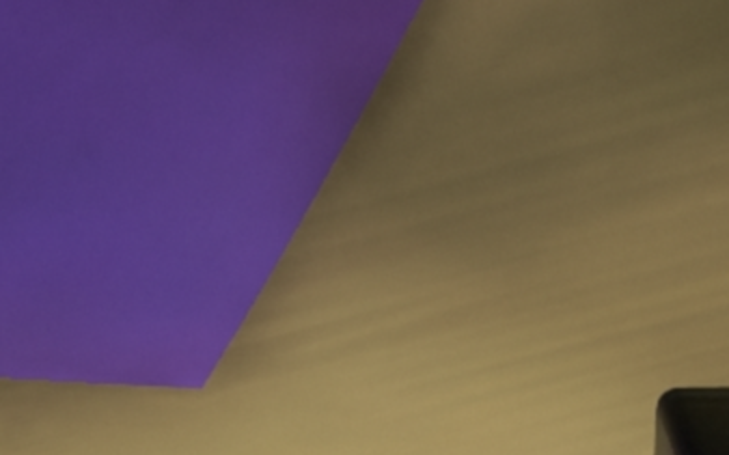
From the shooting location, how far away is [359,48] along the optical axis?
181mm

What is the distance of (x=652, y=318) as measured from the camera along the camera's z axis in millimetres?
239

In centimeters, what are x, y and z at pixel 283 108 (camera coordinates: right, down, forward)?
(-0.8, -1.2, 18.5)

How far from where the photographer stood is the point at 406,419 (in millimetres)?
249

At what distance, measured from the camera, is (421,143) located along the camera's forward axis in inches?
7.95

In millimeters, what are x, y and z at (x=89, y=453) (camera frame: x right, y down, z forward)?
(-37, 30, 243)

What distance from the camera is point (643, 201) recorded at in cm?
21.8

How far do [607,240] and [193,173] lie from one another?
58 millimetres

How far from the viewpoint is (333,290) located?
22.2 centimetres

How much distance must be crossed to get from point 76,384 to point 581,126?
0.236 ft

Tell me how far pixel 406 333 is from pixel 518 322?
0.015 m

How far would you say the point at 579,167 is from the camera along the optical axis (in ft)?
0.689

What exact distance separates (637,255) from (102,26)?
0.274 feet

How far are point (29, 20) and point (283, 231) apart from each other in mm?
44

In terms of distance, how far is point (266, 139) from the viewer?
0.617 ft

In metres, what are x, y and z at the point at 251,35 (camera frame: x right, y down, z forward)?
(-0.011, -0.018, 0.176)

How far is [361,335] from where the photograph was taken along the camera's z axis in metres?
0.231
